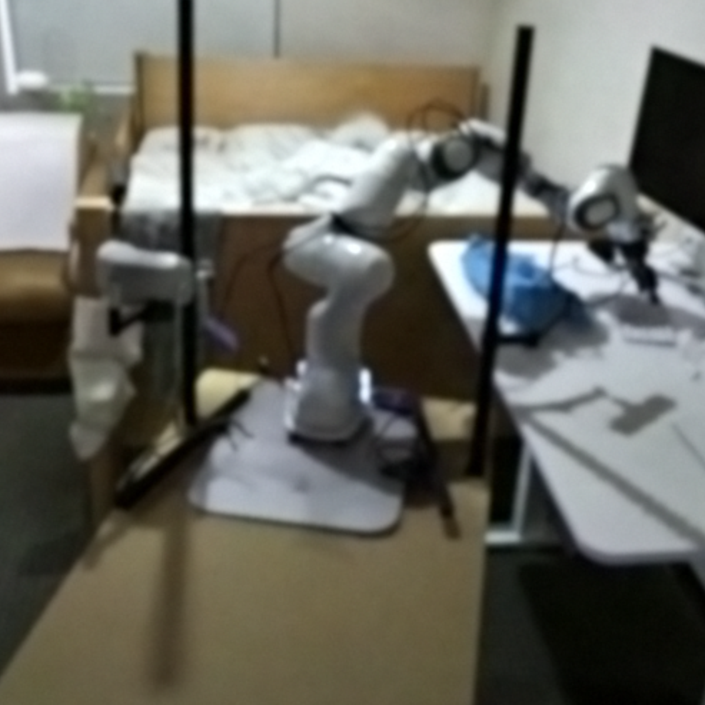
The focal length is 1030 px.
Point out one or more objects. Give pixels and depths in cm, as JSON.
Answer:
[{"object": "white keyboard", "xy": [648, 328], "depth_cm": 231.5}]

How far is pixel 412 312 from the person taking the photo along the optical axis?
2938 mm

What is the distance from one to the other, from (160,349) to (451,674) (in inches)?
57.66

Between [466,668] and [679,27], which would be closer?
[466,668]

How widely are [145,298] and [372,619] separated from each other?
0.75m

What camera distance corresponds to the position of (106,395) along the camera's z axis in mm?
2827

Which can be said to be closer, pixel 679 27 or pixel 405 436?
pixel 405 436

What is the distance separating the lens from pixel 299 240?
6.973 feet

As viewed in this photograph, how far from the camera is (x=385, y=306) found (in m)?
2.92

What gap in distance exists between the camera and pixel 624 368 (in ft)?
7.05

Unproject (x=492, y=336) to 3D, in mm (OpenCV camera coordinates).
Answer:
(270, -32, 1969)

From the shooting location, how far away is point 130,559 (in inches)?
71.28

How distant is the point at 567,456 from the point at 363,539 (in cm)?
39.9

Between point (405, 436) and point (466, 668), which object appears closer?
point (466, 668)

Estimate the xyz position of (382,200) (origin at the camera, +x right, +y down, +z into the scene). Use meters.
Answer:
(0.063, -0.316, 2.114)

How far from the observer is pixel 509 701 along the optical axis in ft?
8.38

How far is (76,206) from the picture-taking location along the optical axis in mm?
2652

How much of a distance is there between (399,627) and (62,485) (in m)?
1.88
